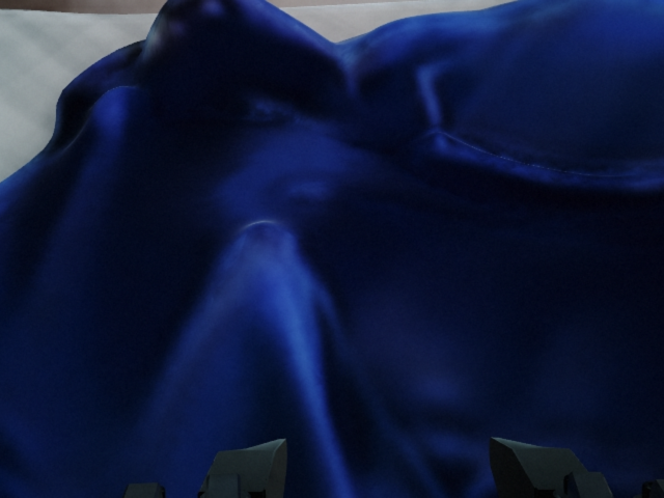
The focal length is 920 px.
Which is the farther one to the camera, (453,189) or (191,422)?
(453,189)

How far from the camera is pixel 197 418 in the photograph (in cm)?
26.4

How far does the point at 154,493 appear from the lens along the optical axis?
14.6cm

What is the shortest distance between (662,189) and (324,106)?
0.14m

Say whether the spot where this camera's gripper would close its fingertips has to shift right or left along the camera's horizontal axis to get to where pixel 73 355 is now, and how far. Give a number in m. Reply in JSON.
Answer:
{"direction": "left", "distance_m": 0.099}

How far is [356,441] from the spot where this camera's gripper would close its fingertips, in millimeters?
39

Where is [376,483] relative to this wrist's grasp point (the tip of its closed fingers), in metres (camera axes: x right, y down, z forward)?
(-0.001, 0.018, 0.035)

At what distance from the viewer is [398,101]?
36.8cm

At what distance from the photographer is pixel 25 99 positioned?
0.45 meters

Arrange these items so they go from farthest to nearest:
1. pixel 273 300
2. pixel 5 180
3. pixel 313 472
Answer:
pixel 5 180 → pixel 273 300 → pixel 313 472

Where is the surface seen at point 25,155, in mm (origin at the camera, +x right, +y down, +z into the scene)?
(-142, -43, 426)

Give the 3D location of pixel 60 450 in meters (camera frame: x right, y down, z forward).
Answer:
(-0.084, 0.063, 0.286)

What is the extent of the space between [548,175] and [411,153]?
0.176 ft

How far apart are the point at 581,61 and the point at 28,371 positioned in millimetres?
232

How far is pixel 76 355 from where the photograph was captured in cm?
30.2

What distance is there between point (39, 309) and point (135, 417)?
71 millimetres

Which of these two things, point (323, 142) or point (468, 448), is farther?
point (323, 142)

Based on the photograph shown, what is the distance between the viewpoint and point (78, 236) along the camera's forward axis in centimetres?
34.6

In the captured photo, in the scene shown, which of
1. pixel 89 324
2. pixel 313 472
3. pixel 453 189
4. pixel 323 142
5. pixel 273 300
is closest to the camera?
pixel 313 472

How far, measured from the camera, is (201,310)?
284 mm

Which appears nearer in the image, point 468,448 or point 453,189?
point 468,448

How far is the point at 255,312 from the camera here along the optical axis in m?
0.28

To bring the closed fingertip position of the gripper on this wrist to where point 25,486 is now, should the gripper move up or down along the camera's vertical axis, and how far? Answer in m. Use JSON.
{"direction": "down", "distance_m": 0.024}

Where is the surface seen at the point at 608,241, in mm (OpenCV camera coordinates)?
(100, -3, 329)

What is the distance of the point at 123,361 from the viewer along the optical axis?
0.944ft

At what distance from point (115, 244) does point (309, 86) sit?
0.12m

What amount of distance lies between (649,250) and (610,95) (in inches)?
2.56
